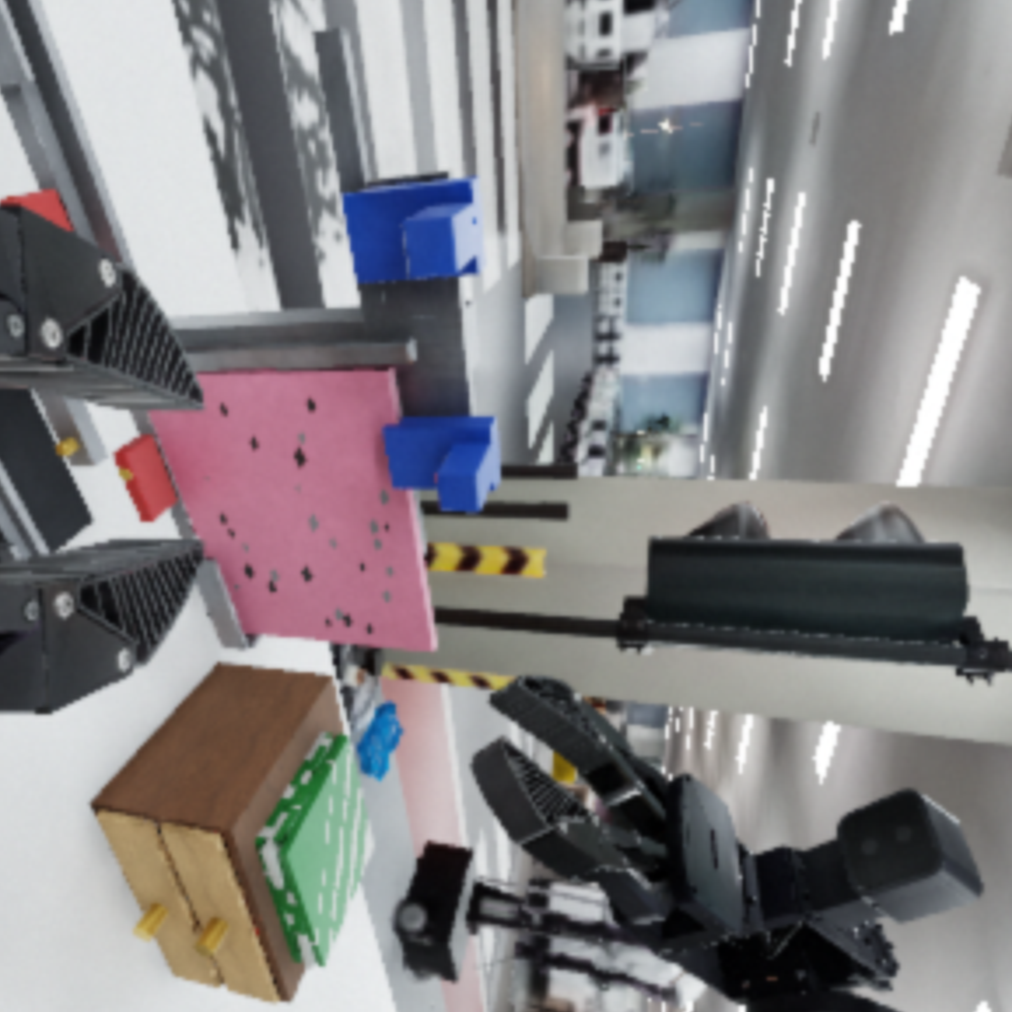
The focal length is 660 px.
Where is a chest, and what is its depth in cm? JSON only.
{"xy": [232, 744], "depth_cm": 53.6}
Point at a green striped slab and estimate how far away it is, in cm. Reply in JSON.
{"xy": [327, 845], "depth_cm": 54.7}
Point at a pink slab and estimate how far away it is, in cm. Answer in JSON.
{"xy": [313, 569], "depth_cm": 33.3}
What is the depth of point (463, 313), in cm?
25.0
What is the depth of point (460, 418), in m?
0.269
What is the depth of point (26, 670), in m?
0.116
